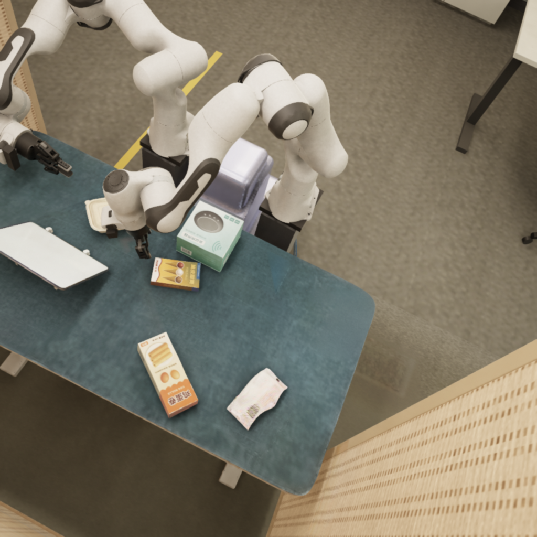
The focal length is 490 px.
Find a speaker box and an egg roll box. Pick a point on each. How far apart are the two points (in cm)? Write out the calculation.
Speaker box: at (203, 238), depth ~ 154.4 cm
Egg roll box: at (159, 352), depth ~ 138.4 cm
Difference in the image plane ~ 34.6 cm
Depth difference = 154.4 - 138.4 = 16.0 cm
Distance = sqrt(difference in the image plane**2 + depth difference**2) = sqrt(34.6**2 + 16.0**2) = 38.1 cm
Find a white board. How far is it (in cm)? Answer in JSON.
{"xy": [36, 251], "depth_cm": 139.8}
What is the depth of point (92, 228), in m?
1.535
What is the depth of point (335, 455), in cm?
142.7
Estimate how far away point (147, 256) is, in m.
1.446
